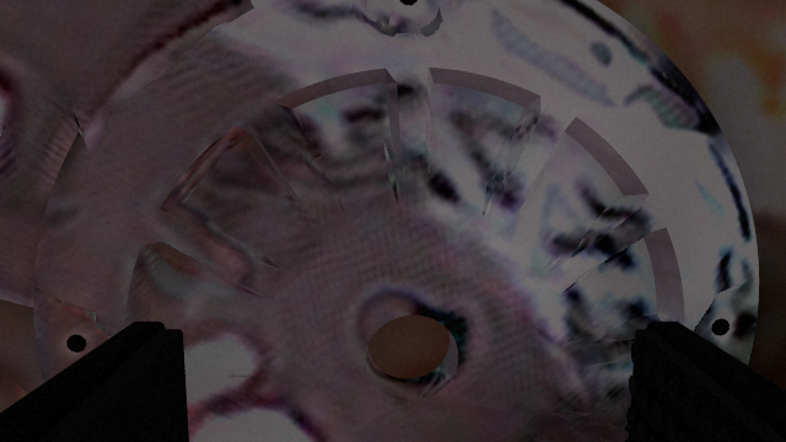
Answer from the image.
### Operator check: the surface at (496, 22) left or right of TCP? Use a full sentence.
For alignment with the surface at (496, 22), the direction of travel is right.

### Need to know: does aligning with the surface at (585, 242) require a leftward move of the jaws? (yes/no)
No

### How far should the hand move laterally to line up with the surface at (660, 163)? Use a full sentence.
I need to move sideways to line up with the surface at (660, 163), and the move is 0.04 metres right.

